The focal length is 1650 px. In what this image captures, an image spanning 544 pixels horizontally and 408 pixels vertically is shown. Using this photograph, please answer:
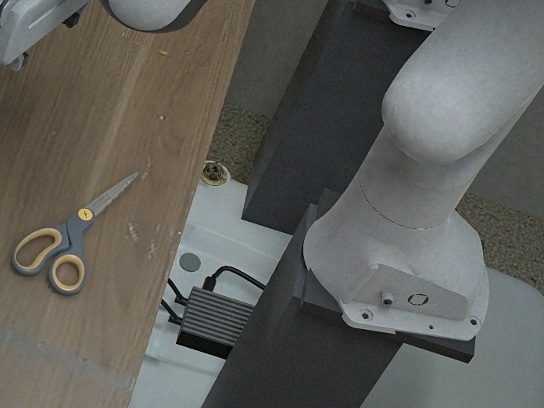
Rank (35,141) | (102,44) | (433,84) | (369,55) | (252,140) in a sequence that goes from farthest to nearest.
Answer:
1. (252,140)
2. (369,55)
3. (102,44)
4. (35,141)
5. (433,84)

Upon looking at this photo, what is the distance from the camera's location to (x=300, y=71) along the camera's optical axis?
2405 mm

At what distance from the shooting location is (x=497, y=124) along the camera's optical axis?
1.572 m

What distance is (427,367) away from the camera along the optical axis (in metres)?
2.461

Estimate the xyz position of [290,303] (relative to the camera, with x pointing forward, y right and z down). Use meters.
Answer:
(1.850, 0.021, 0.112)

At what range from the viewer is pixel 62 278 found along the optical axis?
5.758 ft

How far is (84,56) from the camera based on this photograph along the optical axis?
1.958 meters

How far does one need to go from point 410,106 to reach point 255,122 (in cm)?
163.4

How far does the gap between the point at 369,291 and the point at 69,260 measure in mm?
330

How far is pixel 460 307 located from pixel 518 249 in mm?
1367

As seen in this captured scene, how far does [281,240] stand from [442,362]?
30.7 cm

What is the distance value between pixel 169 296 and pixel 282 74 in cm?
77.9

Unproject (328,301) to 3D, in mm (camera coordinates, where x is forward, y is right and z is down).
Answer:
(1828, 63, 108)

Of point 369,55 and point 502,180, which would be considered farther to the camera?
point 502,180

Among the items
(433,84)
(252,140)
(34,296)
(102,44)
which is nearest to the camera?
(433,84)

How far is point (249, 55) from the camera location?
3.078 meters

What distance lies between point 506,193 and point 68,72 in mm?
1462

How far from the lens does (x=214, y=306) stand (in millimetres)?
2408

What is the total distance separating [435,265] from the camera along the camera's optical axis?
179.5 centimetres

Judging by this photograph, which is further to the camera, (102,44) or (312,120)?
(312,120)

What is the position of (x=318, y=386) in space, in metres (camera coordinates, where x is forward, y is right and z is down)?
(1.961, 0.055, 0.217)

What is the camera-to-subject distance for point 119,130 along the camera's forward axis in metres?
1.906

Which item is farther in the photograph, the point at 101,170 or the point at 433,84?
the point at 101,170
